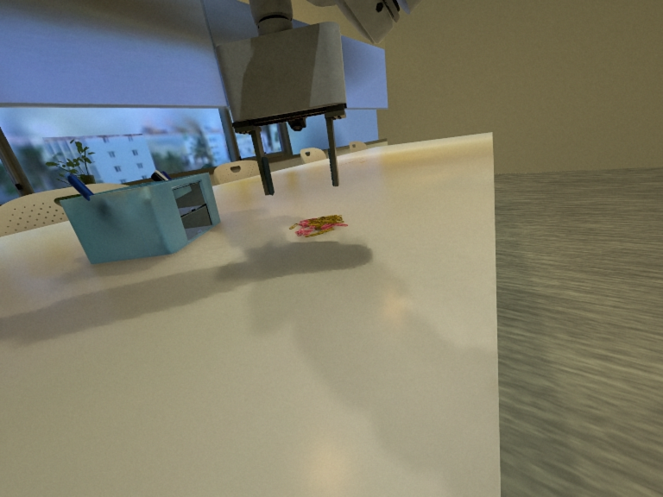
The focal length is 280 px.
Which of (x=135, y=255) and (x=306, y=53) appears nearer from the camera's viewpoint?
(x=306, y=53)

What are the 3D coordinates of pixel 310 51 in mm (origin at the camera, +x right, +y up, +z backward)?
(-26, 240, -337)

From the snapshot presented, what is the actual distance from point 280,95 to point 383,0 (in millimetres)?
209

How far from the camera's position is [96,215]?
399 mm

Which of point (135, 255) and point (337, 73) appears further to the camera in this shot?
point (135, 255)

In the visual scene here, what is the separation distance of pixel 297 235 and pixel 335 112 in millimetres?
177

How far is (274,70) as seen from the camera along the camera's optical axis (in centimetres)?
34.9

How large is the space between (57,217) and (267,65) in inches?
43.01

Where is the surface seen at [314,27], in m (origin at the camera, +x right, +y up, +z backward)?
(-0.020, 0.262, -0.328)

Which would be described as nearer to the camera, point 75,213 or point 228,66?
point 228,66

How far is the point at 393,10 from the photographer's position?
0.184m

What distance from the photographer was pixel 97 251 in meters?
0.421

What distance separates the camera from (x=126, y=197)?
0.388 metres

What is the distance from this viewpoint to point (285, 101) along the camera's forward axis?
1.181 feet

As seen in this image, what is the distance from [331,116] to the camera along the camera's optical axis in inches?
14.32

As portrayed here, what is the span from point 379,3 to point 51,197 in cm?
128.3

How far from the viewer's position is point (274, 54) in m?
0.343

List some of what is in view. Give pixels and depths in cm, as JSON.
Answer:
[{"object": "blue desk organizer", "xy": [172, 223], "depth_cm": 42.3}]
